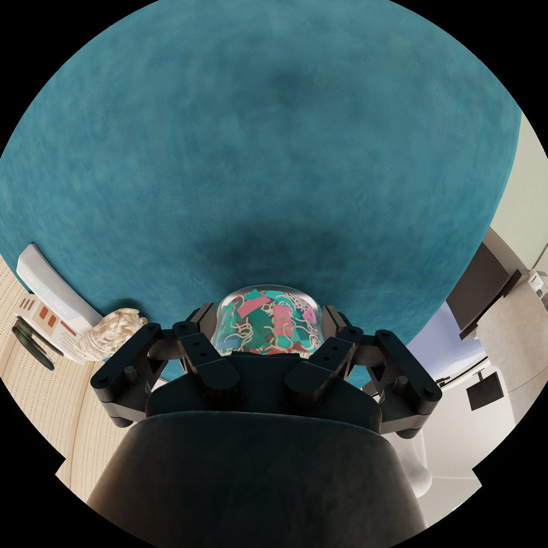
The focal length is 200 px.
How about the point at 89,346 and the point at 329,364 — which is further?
the point at 89,346

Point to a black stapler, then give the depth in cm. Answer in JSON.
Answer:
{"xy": [61, 352], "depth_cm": 22.4}

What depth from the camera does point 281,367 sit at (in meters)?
0.077

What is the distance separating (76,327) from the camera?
196mm

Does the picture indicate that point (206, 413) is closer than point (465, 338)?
Yes

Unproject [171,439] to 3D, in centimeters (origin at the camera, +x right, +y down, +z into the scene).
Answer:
(-1.6, 2.5, 2.1)

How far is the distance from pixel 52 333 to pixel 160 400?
0.390m

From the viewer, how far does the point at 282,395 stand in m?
0.060

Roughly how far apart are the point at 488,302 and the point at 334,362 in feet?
1.105

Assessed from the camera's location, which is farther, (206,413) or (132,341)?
(132,341)

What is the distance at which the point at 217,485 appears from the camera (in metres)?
0.014

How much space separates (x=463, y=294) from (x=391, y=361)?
33.1 cm

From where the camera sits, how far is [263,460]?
1.9 cm

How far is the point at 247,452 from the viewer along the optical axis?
0.78 inches

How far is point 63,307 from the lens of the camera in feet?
0.527

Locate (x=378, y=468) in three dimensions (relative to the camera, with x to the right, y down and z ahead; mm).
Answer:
(16, 30, 19)

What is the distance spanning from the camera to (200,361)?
6.9cm

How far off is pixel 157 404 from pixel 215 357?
29mm
